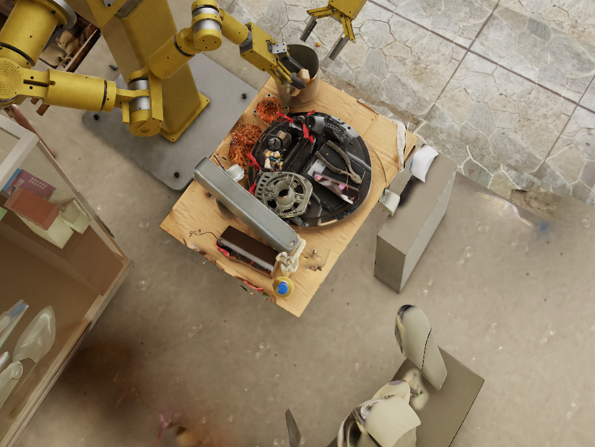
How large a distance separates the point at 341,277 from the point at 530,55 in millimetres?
1072

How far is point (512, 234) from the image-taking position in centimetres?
299.2

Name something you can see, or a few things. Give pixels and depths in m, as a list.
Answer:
- dark rectangular box [243, 244]: 2.524 m
- long grey housing [228, 188]: 2.474 m
- copper wound motor stator [268, 121]: 2.643 m
- large grey box [412, 208]: 2.605 m

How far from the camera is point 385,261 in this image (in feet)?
8.989

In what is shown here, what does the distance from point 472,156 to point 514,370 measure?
709 mm

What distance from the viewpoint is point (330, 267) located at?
253.1 centimetres

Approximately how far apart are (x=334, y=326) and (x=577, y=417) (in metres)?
0.774

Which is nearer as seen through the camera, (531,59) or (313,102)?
(313,102)

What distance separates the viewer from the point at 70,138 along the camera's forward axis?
3189 millimetres

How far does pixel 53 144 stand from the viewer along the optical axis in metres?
3.185

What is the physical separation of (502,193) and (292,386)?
917 millimetres

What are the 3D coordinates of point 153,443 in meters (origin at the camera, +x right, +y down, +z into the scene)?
(-0.430, 0.656, 2.841)

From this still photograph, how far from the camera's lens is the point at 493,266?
2961 millimetres

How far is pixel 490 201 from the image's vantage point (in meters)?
3.033

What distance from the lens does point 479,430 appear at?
2.799 metres

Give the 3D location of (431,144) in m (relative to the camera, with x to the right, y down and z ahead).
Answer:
(0.445, -0.260, 3.109)

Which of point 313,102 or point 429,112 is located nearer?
point 313,102

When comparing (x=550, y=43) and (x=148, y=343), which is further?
(x=550, y=43)
